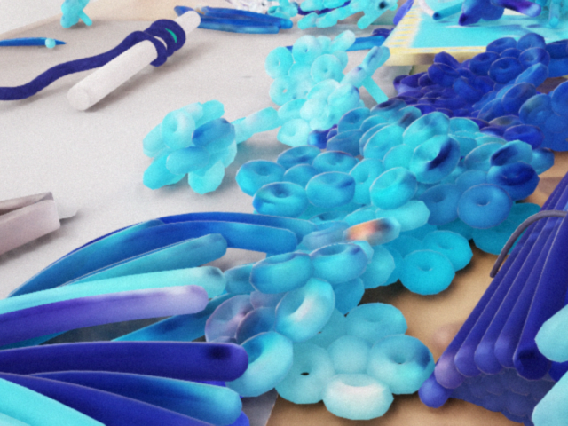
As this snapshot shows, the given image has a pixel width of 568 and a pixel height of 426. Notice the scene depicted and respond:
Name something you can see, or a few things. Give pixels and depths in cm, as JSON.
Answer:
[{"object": "dark blue pipe cleaner", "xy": [111, 54], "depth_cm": 36.0}, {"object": "blue pipe cleaner flower", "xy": [311, 168], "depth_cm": 19.1}]

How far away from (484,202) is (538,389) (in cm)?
6.7

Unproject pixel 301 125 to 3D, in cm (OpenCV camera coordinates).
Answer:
(0.7, -3.3, 25.2)

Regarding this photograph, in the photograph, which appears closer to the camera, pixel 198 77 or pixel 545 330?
pixel 545 330

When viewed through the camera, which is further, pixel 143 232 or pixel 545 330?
pixel 143 232

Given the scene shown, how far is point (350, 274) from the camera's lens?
138 mm

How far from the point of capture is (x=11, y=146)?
11.07 inches

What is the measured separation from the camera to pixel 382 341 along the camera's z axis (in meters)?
0.140

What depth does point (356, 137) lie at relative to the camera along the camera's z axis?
21.2 centimetres

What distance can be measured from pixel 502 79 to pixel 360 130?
3.36 inches

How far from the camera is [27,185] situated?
24.4 cm

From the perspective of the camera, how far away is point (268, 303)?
0.468ft

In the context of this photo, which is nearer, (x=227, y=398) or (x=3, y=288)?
(x=227, y=398)

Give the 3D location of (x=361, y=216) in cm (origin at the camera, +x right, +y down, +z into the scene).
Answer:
(2.0, 0.1, 17.3)

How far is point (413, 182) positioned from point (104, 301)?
0.082 m

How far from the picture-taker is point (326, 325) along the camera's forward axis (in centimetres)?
14.8

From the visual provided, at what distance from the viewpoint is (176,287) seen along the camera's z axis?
0.141 m

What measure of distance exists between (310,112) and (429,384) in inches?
5.61
